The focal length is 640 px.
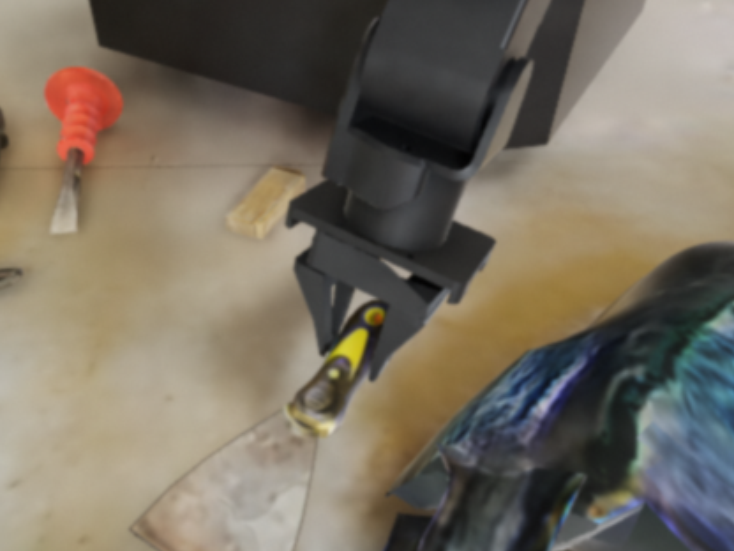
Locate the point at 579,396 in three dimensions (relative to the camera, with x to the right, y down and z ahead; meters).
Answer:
(0.098, 0.056, 0.301)

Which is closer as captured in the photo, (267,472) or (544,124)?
(267,472)

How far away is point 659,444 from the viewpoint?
0.283m

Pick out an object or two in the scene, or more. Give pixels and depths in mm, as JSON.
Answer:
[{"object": "putty knife", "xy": [237, 498], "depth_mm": 315}, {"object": "chisel", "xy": [80, 119], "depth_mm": 637}, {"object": "wooden block", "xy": [242, 211], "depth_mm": 577}]

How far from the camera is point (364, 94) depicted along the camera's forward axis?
0.985 ft

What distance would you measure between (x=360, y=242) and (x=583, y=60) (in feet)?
1.449

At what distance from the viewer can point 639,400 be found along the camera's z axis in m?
0.290

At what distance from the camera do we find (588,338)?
32.8 cm

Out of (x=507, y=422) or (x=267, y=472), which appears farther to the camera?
(x=267, y=472)

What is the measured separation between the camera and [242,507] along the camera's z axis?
0.312 metres

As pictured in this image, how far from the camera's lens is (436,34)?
0.279 m

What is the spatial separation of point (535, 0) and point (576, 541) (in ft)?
0.791

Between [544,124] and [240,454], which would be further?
[544,124]

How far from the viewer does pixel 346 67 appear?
2.048 feet

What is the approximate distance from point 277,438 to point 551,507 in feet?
0.474

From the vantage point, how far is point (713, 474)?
0.920ft

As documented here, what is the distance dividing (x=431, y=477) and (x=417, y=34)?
21.4cm

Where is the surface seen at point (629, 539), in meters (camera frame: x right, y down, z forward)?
(0.119, 0.120, 0.300)
